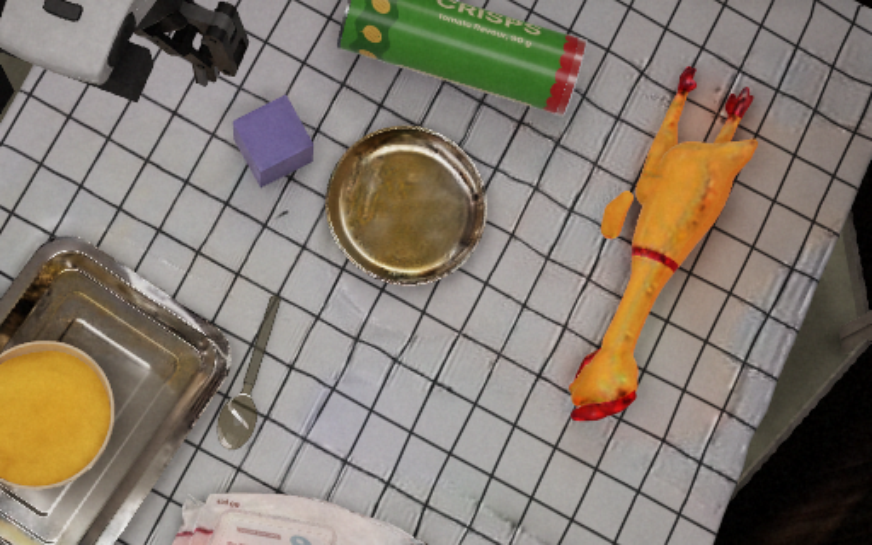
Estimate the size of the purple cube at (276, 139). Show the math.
True size ≈ 6.0 cm
Opposite edges: (243, 156), (303, 126)
Size in pixels = √((303 - 243)² + (156 - 126)²) = 67 px
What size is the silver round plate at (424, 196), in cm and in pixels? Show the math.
True size ≈ 13.9 cm
Opposite edges: (325, 206), (486, 206)
Size in pixels = 486 - 325 = 161 px
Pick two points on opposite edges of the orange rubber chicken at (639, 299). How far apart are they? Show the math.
True size ≈ 25.6 cm
Opposite edges: (590, 420), (705, 143)
Size in pixels = √((705 - 590)² + (420 - 143)²) = 300 px
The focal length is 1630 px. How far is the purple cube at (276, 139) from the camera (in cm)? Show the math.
Depth = focal length · true size / size in pixels = 1630 · 6.0 / 67 = 146.0 cm
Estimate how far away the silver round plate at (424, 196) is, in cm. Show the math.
Depth = focal length · true size / size in pixels = 1630 · 13.9 / 161 = 140.7 cm
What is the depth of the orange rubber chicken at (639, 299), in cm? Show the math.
Depth = focal length · true size / size in pixels = 1630 · 25.6 / 300 = 139.1 cm
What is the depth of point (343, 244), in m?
1.391
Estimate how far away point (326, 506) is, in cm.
133.5
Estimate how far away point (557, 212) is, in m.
1.425
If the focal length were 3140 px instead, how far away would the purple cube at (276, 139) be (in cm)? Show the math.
Depth = focal length · true size / size in pixels = 3140 · 6.0 / 67 = 281.2 cm
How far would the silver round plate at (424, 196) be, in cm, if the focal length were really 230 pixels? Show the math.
Depth = focal length · true size / size in pixels = 230 · 13.9 / 161 = 19.9 cm
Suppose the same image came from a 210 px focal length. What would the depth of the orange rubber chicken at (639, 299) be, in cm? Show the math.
Depth = focal length · true size / size in pixels = 210 · 25.6 / 300 = 17.9 cm
